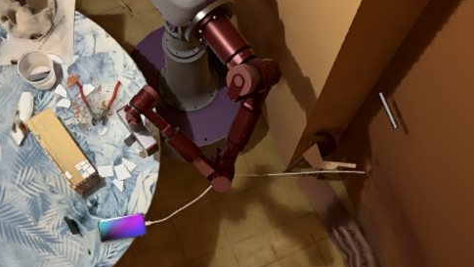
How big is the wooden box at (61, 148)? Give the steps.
Physical span ≈ 29.0 cm
Endpoints: (37, 114), (88, 187)
Apparent span = √((88 - 37)² + (187 - 114)²) = 89 px
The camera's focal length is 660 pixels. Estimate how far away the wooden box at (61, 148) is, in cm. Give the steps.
Depth = focal length · physical span / apparent span = 660 · 29.0 / 89 = 215.1 cm
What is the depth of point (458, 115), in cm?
171.5
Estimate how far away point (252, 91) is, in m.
1.86
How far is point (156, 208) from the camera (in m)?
2.97
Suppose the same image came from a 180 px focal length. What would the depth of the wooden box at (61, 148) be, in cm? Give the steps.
Depth = focal length · physical span / apparent span = 180 · 29.0 / 89 = 58.7 cm
